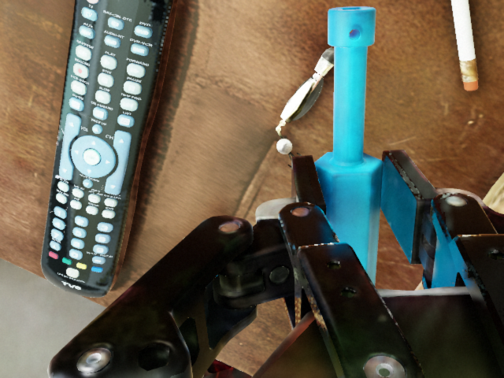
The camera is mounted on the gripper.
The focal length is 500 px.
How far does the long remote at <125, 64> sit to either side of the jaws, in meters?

left 0.096

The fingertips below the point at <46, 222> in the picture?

no

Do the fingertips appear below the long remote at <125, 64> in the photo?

yes

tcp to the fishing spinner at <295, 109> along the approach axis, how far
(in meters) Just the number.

0.108

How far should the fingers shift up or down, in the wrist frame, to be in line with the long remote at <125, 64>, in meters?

up 0.017

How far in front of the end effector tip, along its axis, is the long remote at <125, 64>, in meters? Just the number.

0.103

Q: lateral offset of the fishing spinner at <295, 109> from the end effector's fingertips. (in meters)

left 0.008

